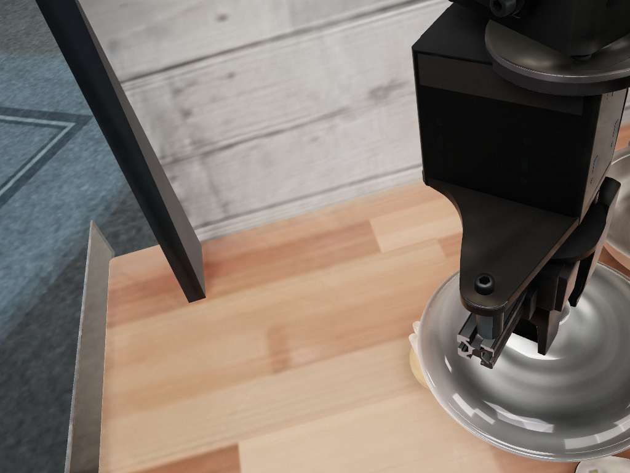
Pixel x=624, y=205 — depth?
1) 24.4 inches 2) 12.2 inches 3) 6.1 inches
2) 12.2 inches
How far into the scene is pixel x=609, y=175, counting from the camera?
1) 49.3 inches 2) 100.0 inches 3) 12.0 inches 4) 24.3 inches
3) 12.0 inches
Any idea how far pixel x=624, y=205 is from pixel x=609, y=175?
1) 0.8 inches 2) 1.4 inches
1) 0.8 inches
I want to know how far pixel x=577, y=42 is from the camera.
1) 8.8 inches 2) 4.5 inches
2) 4.5 inches
